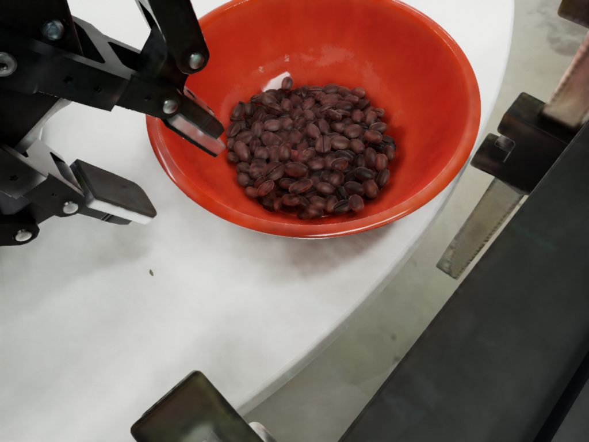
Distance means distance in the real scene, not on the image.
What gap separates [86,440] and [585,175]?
230mm

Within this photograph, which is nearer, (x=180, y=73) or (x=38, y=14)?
(x=38, y=14)

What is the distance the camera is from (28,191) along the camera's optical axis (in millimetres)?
159

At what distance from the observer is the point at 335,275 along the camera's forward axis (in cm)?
24.6

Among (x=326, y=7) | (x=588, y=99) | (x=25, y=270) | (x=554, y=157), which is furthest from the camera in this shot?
(x=326, y=7)

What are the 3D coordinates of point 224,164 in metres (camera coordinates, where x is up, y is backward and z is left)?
(0.032, -0.270, 0.040)

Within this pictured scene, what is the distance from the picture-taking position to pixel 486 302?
0.144 meters

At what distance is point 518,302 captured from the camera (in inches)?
5.65

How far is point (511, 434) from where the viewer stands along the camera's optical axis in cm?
12.6

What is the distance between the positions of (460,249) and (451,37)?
150 millimetres

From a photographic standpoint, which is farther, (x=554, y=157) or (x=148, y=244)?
(x=148, y=244)

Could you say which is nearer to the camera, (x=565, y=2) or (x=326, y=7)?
(x=565, y=2)

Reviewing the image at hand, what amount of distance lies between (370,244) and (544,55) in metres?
1.328

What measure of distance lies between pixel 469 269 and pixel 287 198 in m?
0.866

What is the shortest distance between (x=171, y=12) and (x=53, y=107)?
46 millimetres

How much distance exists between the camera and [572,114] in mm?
206

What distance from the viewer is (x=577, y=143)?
17.1 centimetres

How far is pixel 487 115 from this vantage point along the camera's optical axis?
29.2 centimetres

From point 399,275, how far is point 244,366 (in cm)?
83.5

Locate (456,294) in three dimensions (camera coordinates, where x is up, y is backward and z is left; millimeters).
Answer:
(-22, -145, -50)

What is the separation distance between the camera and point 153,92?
0.520 feet

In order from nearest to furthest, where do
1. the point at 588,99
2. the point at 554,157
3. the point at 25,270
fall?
the point at 588,99 < the point at 554,157 < the point at 25,270

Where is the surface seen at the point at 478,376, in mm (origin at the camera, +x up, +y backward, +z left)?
(-44, -134, -52)
